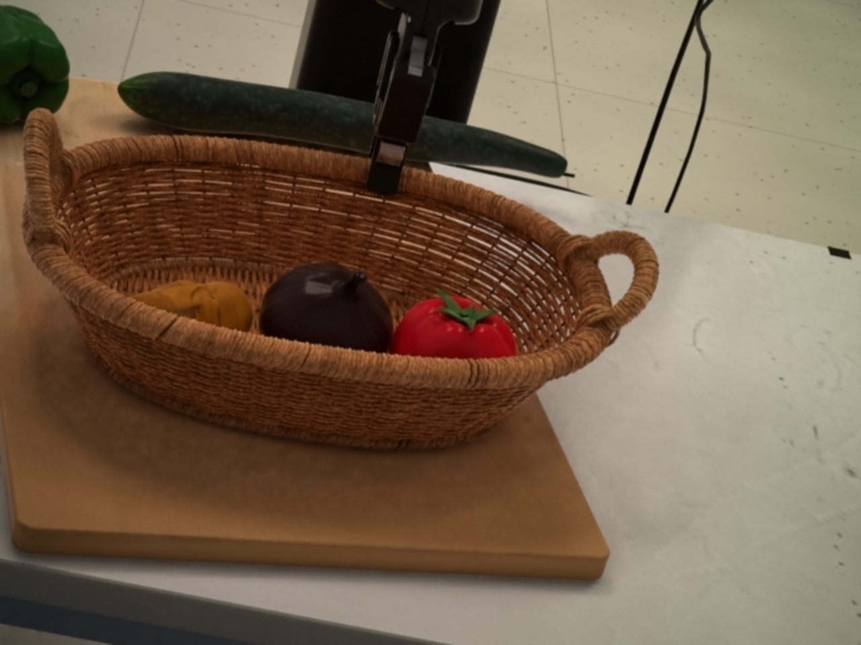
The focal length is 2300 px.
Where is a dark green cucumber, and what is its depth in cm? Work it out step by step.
Location: (249, 107)
Edge pixels: (242, 133), (250, 82)
Size in pixels = √((250 − 242)² + (133 − 82)²) = 52 px
Real size ≈ 3.9 cm
Depth = focal length × real size / size in pixels = 2300 × 3.9 / 52 = 172.5 cm
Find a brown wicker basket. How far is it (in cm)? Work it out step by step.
Location: (104, 312)
Edge pixels: (26, 248), (613, 343)
Size in pixels = √((613 − 26)² + (343 − 248)²) = 595 px
Real size ≈ 36.2 cm
Depth = focal length × real size / size in pixels = 2300 × 36.2 / 595 = 139.9 cm
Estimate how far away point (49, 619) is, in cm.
134.7
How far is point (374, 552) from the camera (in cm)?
134.4
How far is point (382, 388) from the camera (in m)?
1.373
